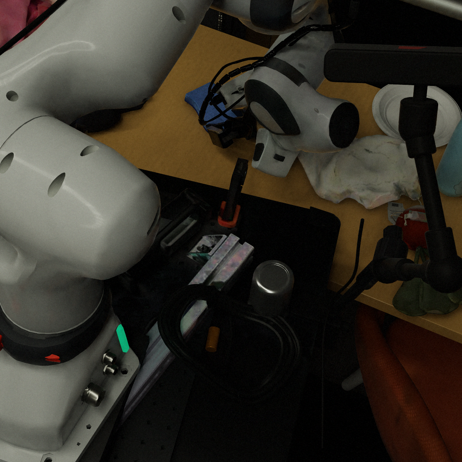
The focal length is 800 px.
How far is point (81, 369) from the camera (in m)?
0.85
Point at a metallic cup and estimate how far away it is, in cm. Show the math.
Position in the image: (271, 292)
Endpoints: (251, 284), (291, 292)
Size in pixels = sqrt((291 - 251)^2 + (292 - 284)^2) = 41 px
Physical size ≈ 5.3 cm
Distance from the camera = focal length * physical size / size in pixels = 800 * 5.3 / 41 = 103.4 cm
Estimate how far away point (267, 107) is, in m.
1.17
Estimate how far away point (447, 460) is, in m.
1.22
